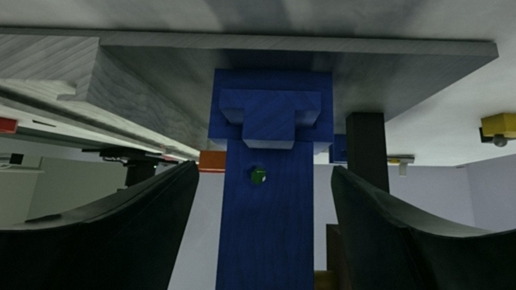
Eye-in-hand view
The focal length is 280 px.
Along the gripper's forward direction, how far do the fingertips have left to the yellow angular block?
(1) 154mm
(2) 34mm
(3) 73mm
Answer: (3)
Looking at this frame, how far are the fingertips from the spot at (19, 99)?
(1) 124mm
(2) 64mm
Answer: (1)
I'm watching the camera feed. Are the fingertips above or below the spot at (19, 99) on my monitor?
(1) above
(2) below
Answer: (2)
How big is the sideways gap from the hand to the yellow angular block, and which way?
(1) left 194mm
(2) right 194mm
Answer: (2)
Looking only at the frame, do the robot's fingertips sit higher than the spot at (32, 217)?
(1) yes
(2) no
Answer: (1)
